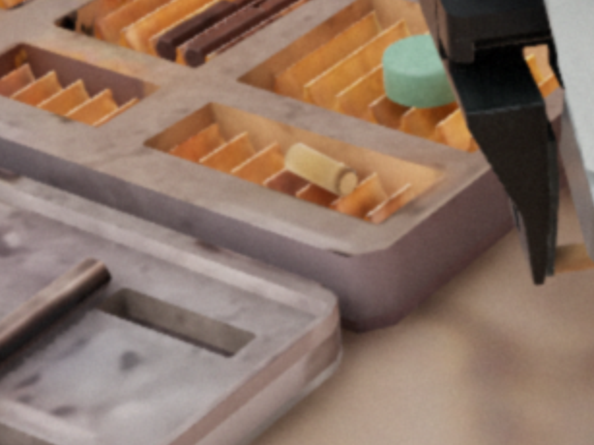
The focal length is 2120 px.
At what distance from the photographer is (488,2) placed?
0.522 m

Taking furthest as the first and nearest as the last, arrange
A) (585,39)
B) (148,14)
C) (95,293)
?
(148,14)
(95,293)
(585,39)

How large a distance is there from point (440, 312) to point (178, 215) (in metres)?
0.086

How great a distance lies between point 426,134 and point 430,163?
1.94 inches

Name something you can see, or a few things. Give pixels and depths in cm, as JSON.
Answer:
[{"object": "pale yellow cylinder", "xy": [322, 177], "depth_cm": 65.5}]

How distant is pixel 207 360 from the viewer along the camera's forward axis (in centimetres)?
59.9

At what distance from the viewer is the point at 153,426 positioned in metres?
0.575

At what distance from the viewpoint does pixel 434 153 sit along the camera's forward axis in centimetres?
65.7

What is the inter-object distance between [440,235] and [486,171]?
27 mm

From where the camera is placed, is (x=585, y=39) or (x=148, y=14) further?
(x=148, y=14)

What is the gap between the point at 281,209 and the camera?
0.637 metres

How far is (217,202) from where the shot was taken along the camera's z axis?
2.116 ft

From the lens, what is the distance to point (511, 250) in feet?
2.159

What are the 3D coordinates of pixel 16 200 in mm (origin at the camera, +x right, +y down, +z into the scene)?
(-89, -7, 682)

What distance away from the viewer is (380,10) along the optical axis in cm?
76.2

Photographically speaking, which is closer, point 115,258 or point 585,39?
point 585,39

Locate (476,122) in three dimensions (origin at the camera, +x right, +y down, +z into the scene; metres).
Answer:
(0.045, -0.025, 0.532)

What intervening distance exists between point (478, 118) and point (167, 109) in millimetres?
190
